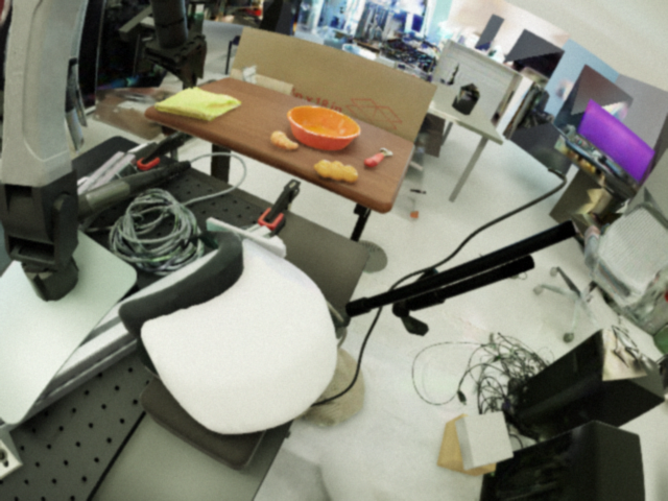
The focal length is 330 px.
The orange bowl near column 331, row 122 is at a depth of seventy-three centimetres.
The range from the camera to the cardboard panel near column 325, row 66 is eighty centimetres.
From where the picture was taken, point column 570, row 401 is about eighty-four centimetres away.
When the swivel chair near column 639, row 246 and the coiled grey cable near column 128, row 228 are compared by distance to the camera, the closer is the coiled grey cable.
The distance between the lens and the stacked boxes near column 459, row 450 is eighty-nine centimetres.
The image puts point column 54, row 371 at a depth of twenty-one centimetres.
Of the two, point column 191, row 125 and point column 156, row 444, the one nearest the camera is point column 156, row 444.
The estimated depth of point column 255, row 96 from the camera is seventy-eight centimetres.
